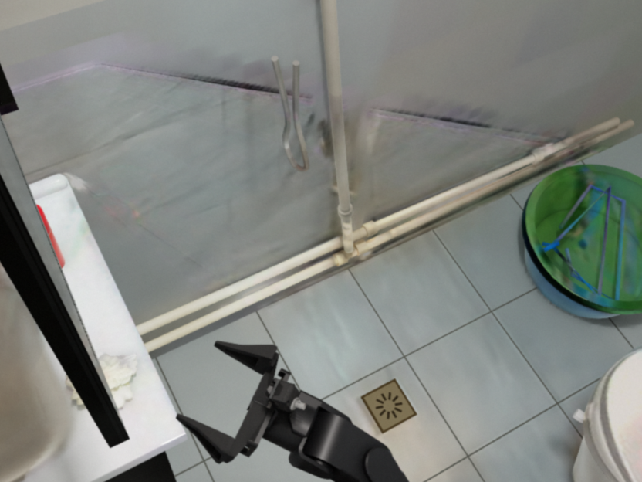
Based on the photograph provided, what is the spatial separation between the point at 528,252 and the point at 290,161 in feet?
2.905

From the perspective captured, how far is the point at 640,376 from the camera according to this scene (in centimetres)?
156.6

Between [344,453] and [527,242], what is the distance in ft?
4.230

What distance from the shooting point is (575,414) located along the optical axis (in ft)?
5.161

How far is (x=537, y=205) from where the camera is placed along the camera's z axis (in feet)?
6.965

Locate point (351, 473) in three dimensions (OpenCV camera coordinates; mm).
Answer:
(37, 279, 903)

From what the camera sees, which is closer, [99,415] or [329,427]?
[99,415]

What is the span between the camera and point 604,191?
2.221 meters

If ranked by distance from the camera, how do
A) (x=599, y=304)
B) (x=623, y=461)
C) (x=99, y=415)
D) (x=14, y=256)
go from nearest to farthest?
1. (x=14, y=256)
2. (x=99, y=415)
3. (x=623, y=461)
4. (x=599, y=304)

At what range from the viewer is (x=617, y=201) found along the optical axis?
2.226 m

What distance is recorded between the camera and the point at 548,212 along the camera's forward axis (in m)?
2.241

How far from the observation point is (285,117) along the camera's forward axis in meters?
1.319

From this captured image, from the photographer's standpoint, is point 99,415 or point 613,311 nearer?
point 99,415

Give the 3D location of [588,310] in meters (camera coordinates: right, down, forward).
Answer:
(0.731, 0.191, 2.041)

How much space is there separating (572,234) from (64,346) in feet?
6.520

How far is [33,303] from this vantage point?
0.424m

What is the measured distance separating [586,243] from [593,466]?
84.1cm
